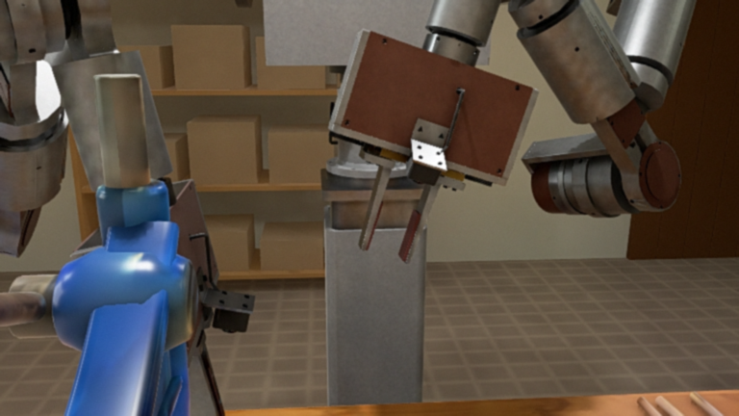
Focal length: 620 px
Q1. Tell me the distance from the camera to the blue eyelet press at pixel (90, 308). Use a full sentence.
A1. In this image, the depth of the blue eyelet press at pixel (90, 308) is roughly 22.9 centimetres.

Q2. Determine whether the thin rod at pixel (704, 403) is positioned at a distance of less than 46 centimetres from the camera.
A2. No

Q3. What's the z-distance of point (307, 42) from the camera? Use a full sentence.
A3. The range from the camera to point (307, 42) is 75.9 centimetres.

Q4. Which of point (126, 231) and point (314, 35) is at the greater distance from the camera? Use a full sentence.
A4. From the camera's viewpoint, the farther of point (126, 231) and point (314, 35) is point (314, 35).

